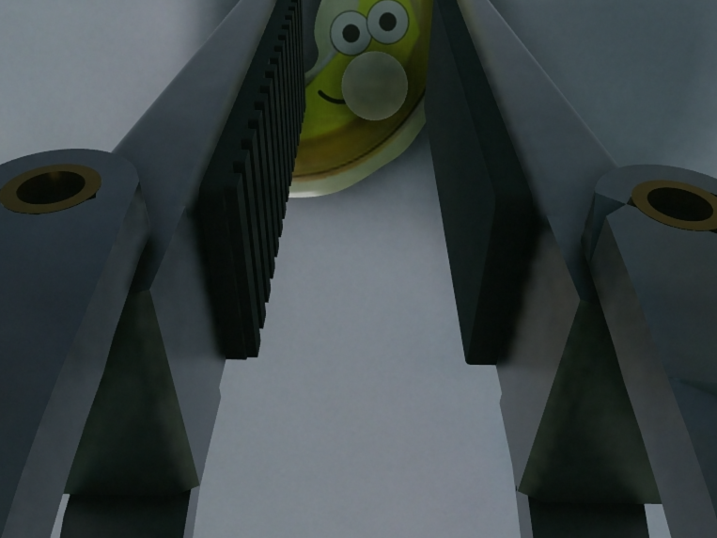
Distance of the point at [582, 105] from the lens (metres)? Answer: 0.129 metres
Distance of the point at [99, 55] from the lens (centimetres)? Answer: 12.7 centimetres
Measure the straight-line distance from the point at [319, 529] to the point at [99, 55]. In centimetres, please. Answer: 12.5 centimetres
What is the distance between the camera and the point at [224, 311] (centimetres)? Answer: 5.8 centimetres
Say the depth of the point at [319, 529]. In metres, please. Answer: 0.161 metres
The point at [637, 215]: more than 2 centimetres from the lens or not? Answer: Yes
